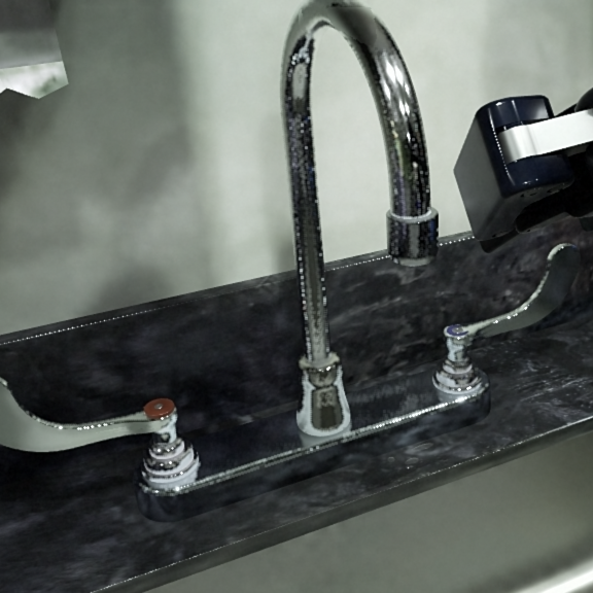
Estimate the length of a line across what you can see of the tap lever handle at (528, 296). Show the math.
Actual span ≈ 12.1 cm
Opposite edges: (448, 356), (580, 259)
Span in pixels = sqrt((580 - 448)^2 + (356 - 259)^2) = 164 px
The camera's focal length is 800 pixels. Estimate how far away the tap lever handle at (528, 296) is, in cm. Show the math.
Depth = focal length * actual span / span in pixels = 800 * 12.1 / 164 = 59.0 cm
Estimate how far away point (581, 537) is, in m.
0.621
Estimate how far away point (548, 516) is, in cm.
59.5
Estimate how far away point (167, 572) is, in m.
0.456
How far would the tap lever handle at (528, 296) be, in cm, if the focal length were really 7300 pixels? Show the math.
Depth = focal length * actual span / span in pixels = 7300 * 12.1 / 164 = 538.6 cm
